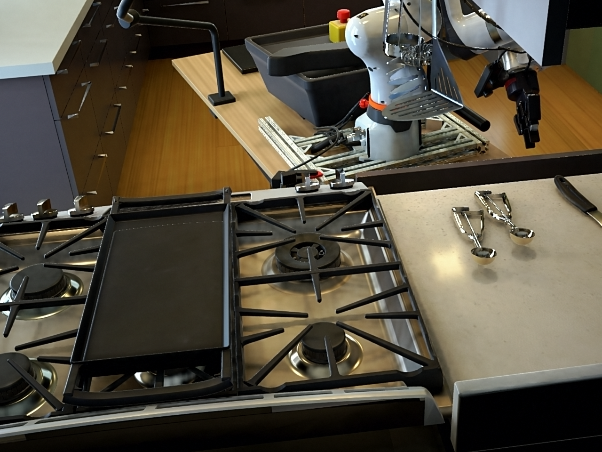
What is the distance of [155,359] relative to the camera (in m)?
1.011

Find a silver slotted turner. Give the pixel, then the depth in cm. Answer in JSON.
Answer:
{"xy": [435, 67], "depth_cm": 85.7}

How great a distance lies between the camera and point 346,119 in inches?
79.45

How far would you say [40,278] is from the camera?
1.296 m

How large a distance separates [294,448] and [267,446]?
0.120 feet

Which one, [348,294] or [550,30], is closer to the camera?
[550,30]

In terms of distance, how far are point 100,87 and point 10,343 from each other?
81.74 inches

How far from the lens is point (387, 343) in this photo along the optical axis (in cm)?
104.6

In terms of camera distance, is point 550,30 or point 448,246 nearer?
point 550,30

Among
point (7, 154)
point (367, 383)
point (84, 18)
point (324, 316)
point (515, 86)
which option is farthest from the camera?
point (84, 18)

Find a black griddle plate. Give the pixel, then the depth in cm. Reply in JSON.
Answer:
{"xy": [173, 303], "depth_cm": 111.8}

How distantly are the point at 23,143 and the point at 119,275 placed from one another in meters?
1.423

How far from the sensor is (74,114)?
2.599m

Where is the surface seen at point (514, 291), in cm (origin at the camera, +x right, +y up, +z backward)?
(34.7, -10.7, -120.5)

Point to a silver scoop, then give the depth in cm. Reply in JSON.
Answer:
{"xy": [527, 234], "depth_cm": 130.3}

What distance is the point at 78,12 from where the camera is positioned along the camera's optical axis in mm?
2741

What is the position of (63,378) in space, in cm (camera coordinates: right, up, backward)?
(-36.3, -23.3, -113.3)

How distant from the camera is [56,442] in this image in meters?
0.921

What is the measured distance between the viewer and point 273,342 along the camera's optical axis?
46.33 inches

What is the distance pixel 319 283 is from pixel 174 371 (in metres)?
0.261
